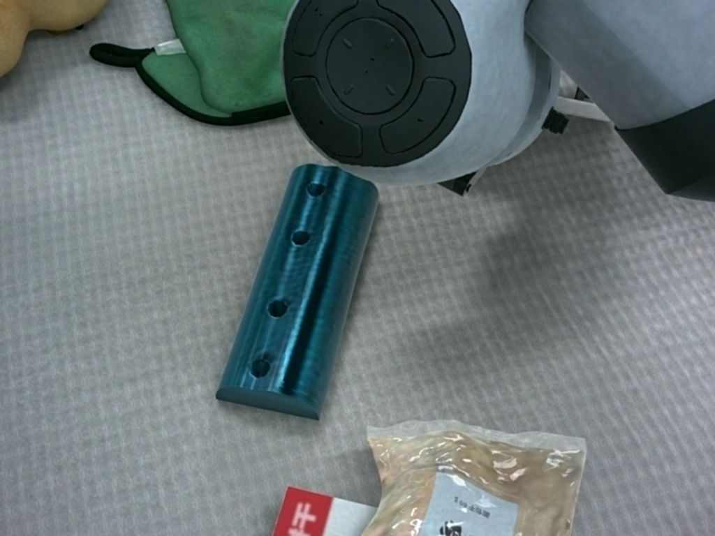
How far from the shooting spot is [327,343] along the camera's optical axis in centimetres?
61.3

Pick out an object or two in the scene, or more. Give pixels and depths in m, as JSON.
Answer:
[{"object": "teal long block", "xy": [287, 331], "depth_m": 0.606}]

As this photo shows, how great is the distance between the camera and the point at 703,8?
35.0cm

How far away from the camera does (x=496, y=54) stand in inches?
14.10

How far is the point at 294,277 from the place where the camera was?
2.071ft

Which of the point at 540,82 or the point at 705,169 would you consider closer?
the point at 705,169

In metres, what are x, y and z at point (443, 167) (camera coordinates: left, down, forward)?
(-0.030, -0.035, 0.379)

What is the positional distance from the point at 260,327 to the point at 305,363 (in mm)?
35

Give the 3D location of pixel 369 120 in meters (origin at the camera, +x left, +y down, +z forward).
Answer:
(-0.004, -0.050, 0.360)

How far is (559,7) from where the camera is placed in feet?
1.233

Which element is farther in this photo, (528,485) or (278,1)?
(278,1)

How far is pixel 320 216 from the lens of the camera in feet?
2.162

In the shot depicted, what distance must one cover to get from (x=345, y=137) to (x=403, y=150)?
0.82 inches

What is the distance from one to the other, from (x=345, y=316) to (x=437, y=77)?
305mm

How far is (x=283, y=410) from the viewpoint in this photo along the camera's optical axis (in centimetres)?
59.9

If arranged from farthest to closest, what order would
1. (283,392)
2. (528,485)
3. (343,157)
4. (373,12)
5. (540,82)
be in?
(283,392)
(528,485)
(540,82)
(343,157)
(373,12)

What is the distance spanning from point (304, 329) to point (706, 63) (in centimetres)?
31.1

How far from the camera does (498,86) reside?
1.195ft
